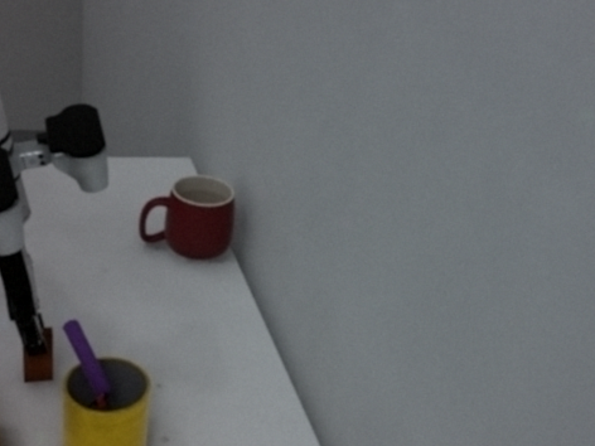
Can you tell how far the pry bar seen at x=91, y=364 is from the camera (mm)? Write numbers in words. Seven hundred sixty-one millimetres.
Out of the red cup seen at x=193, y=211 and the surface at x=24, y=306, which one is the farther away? The red cup seen at x=193, y=211.
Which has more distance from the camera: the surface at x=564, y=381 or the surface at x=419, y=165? The surface at x=419, y=165.
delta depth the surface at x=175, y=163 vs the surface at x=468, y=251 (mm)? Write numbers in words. Seven hundred thirty-two millimetres.
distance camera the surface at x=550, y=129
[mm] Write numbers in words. Four hundred ninety-three millimetres.
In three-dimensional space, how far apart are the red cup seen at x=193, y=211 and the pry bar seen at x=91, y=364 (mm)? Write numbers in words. Three hundred twenty-four millimetres.
